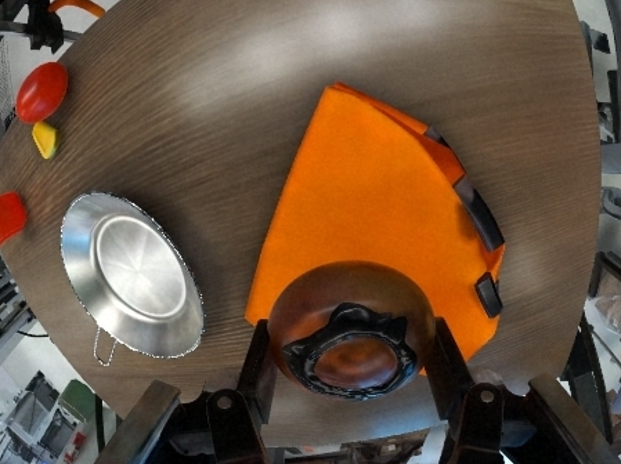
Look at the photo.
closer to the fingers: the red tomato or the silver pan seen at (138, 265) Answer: the silver pan
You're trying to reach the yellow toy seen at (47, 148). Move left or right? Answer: left
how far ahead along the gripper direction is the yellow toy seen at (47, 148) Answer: 48 mm
